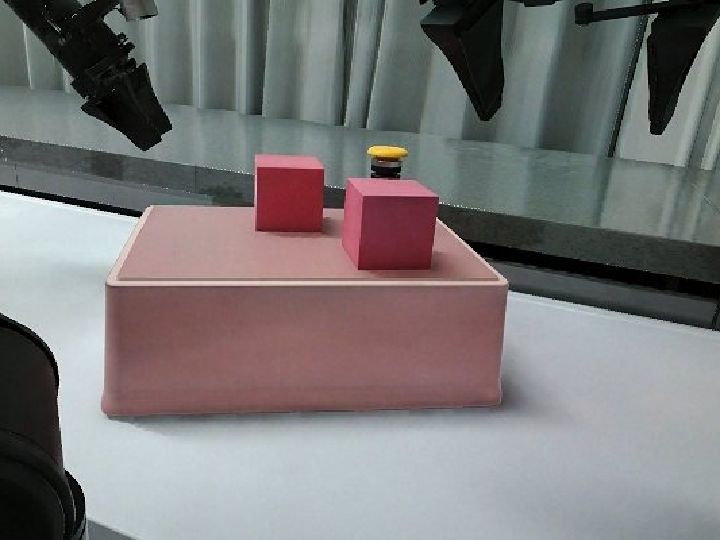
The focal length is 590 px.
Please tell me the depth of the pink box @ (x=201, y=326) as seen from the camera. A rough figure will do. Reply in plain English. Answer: It's roughly 0.42 m from the lens.
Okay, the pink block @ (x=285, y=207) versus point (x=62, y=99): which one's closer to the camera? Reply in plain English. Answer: The pink block @ (x=285, y=207) is nearer.
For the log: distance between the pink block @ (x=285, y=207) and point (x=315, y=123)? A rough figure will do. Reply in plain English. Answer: About 0.92 m.
